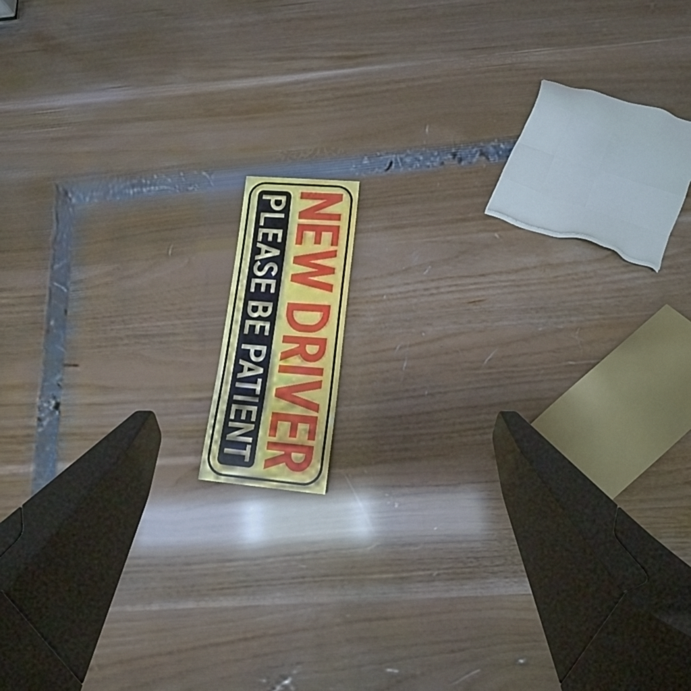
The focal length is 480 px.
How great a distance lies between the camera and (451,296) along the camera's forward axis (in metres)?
0.401

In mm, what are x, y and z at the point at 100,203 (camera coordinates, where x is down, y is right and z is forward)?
(-130, -223, 438)

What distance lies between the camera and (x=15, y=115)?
18.22 inches

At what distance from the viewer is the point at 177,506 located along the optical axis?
380 millimetres

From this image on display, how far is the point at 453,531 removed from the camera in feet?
1.196

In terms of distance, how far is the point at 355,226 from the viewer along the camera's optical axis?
0.419 metres

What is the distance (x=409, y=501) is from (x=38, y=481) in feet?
0.986

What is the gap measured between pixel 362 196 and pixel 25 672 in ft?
1.302

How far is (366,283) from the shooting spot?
408 mm

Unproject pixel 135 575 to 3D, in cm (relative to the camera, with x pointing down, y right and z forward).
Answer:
(17.8, -16.3, 37.2)

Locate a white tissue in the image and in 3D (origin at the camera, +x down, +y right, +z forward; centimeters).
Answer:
(629, 210), at (-11.4, 24.0, 40.5)

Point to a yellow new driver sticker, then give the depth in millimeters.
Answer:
(277, 349), 400 millimeters

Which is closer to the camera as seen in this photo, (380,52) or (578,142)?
(578,142)

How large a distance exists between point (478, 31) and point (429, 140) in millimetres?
123

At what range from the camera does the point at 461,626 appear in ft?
1.152

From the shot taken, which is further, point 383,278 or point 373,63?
point 373,63

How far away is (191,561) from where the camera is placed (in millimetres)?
371

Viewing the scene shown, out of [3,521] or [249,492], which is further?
[249,492]

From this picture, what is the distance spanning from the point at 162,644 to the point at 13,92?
0.518 metres
